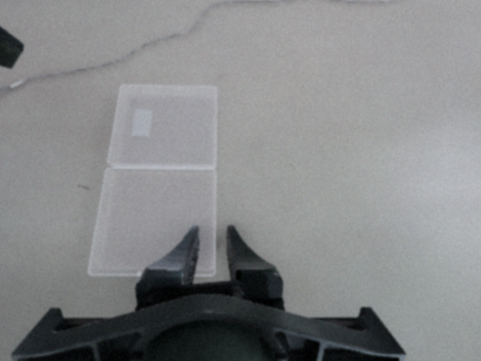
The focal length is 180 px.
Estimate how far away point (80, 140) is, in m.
0.202
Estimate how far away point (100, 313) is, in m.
0.159
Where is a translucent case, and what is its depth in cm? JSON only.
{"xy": [166, 134], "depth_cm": 20.3}
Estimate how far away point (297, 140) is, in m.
0.205
